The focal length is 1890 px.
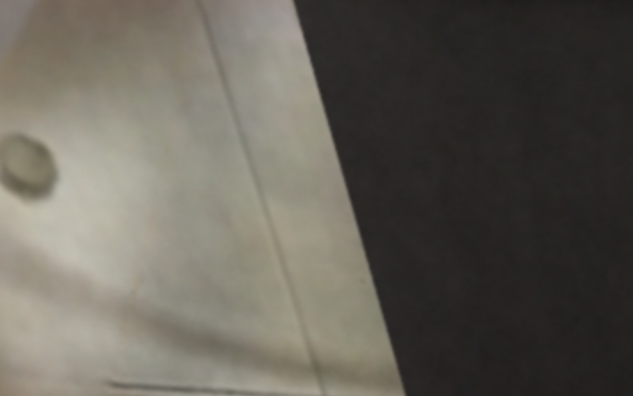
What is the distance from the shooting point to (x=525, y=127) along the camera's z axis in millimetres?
495

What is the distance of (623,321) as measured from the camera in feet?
1.720

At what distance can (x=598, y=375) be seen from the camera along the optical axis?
54.4 centimetres

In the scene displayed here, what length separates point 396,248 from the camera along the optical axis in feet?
1.811

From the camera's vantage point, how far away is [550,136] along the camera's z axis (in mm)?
493

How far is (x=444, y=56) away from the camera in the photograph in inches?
19.40

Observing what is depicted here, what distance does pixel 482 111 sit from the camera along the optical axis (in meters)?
0.499

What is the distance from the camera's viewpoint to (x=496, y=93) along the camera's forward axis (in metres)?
0.492
